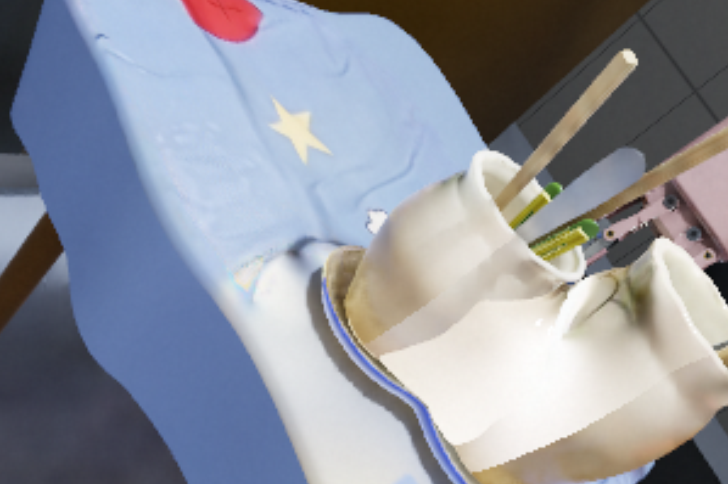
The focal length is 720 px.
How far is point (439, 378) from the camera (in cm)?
37.7
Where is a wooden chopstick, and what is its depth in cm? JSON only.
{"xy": [622, 59], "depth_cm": 24.8}
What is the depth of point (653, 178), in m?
0.296
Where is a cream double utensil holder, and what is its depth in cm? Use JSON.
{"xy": [466, 302], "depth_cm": 34.1}
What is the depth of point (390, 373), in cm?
40.3
